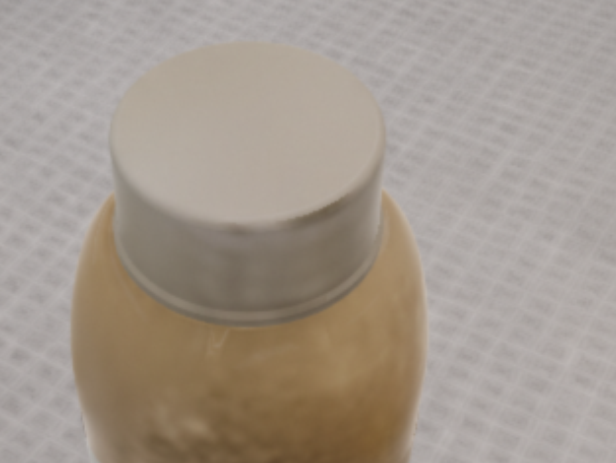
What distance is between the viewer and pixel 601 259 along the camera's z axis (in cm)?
39.1

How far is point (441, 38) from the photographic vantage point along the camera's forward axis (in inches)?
18.70

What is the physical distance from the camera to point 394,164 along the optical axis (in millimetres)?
421

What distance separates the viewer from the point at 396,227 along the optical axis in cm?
17.9

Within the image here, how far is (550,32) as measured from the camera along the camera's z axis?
479 millimetres

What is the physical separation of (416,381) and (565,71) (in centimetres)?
30.7

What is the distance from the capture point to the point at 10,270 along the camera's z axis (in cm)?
37.8

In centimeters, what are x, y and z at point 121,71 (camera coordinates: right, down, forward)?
(-7.6, -6.4, 45.5)

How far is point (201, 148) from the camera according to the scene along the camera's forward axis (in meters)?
0.157

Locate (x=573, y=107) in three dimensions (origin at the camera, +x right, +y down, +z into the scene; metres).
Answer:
(0.102, -0.047, 0.446)

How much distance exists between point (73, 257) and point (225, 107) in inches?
9.14

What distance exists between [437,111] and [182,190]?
301mm

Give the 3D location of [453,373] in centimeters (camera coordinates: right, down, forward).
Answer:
(4.6, 4.5, 35.4)

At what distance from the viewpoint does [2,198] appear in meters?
0.403

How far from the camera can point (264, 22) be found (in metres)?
0.480
